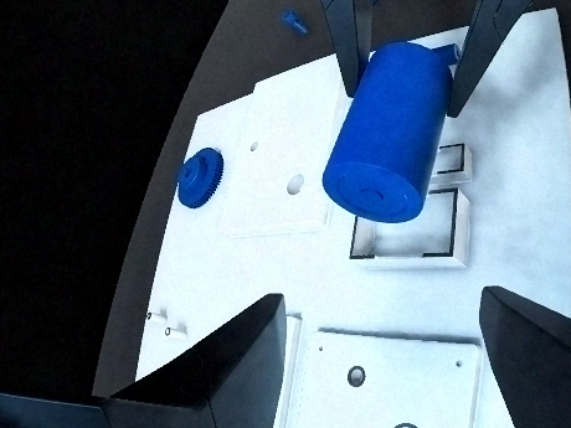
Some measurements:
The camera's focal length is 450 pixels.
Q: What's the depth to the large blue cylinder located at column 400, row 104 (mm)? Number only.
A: 133
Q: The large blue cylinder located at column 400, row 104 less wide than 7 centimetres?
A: yes
